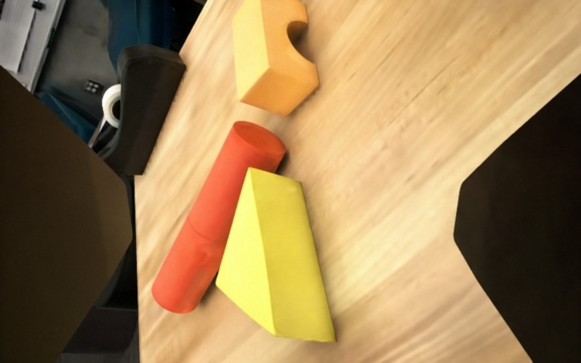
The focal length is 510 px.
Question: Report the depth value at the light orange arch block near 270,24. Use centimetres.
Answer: Depth: 32.7cm.

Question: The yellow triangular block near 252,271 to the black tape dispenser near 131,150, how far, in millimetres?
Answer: ~348mm

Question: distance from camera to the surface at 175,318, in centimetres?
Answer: Roughly 44.0cm from the viewpoint.

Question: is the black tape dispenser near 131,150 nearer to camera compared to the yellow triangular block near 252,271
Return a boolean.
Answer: False

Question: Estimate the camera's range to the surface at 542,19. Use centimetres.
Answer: Estimated at 20.4cm.

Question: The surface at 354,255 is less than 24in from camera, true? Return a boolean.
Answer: True

